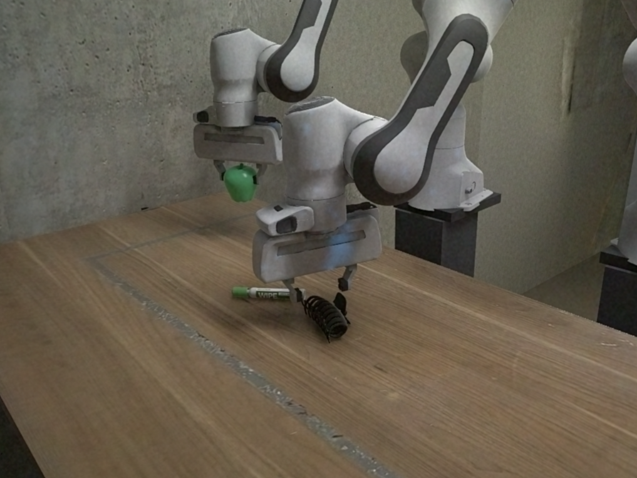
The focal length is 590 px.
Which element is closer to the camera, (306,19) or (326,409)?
(326,409)

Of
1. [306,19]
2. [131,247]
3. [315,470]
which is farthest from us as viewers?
[131,247]

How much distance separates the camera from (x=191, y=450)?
25.62 inches

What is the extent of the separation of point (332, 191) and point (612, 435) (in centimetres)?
45.0

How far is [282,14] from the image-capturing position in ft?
5.23

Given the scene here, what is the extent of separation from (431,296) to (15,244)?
89.6 centimetres

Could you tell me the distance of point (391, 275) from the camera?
1.07 meters

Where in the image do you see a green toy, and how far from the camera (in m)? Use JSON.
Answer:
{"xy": [236, 178], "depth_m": 1.185}

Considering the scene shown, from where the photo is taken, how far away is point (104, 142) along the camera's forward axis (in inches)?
54.19

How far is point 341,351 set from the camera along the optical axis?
0.83 metres

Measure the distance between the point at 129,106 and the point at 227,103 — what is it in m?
0.39

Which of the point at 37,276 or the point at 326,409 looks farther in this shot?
the point at 37,276

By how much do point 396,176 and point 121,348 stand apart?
1.529ft

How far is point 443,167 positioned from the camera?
132.9 cm

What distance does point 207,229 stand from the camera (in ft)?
4.36

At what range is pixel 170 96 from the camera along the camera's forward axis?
1451mm

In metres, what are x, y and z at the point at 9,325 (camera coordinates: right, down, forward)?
(-0.489, 0.137, 0.934)

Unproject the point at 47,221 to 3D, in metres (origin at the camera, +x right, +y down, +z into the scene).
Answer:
(-0.615, -0.040, 1.342)
